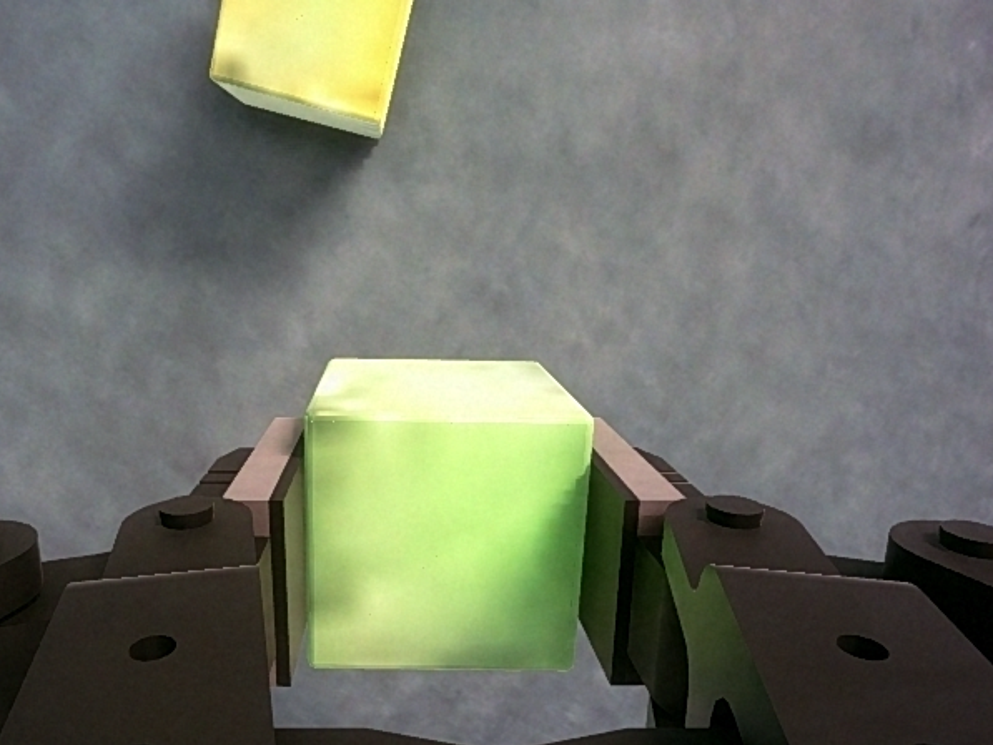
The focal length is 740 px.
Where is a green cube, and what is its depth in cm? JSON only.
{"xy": [501, 446], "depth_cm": 8.9}
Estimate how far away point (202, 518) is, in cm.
6.8
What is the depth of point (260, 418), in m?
0.197
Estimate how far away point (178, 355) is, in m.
0.192
